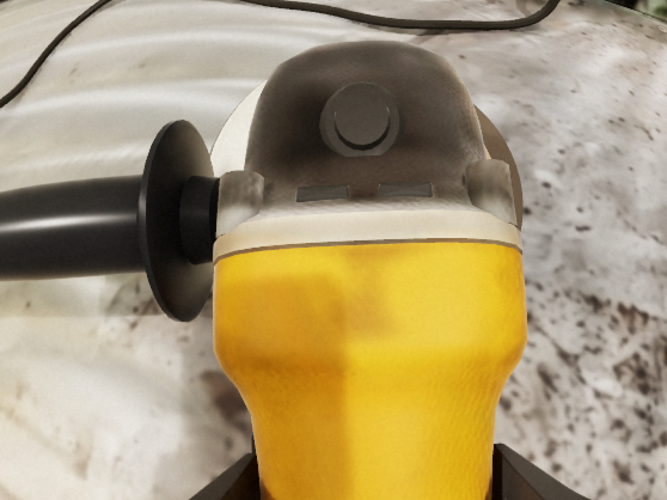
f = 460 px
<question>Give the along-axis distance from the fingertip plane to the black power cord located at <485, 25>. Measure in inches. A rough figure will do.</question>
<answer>10in</answer>
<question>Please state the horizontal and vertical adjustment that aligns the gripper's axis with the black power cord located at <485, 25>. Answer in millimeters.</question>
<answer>Right by 85mm, up by 158mm</answer>
